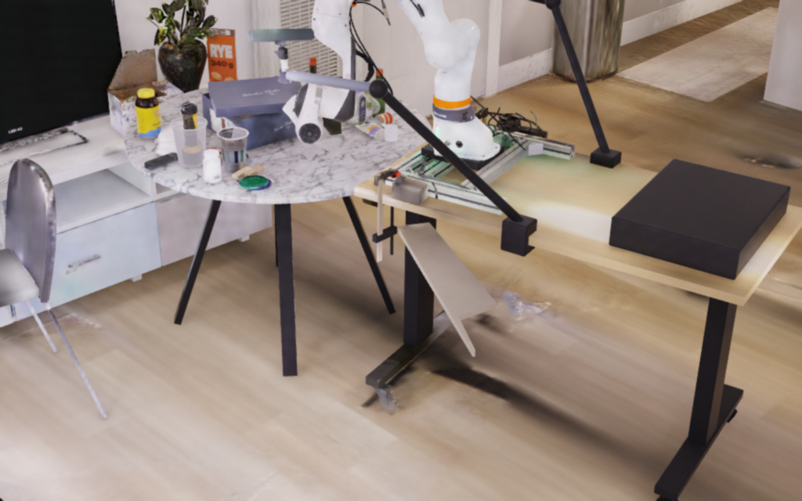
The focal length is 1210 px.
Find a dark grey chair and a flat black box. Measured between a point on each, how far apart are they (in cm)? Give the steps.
Dark grey chair: pixel (30, 192), depth: about 379.3 cm
Flat black box: pixel (694, 211), depth: about 335.5 cm
Difference in the image plane: about 197.2 cm
Depth difference = 379.3 - 335.5 = 43.8 cm
Total distance = sqrt(difference in the image plane^2 + depth difference^2) = sqrt(197.2^2 + 43.8^2) = 202.0 cm
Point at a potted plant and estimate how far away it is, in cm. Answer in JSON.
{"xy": [173, 60], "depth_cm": 455.3}
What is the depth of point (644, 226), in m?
3.28
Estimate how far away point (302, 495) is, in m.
3.63
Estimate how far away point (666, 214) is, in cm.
333.5
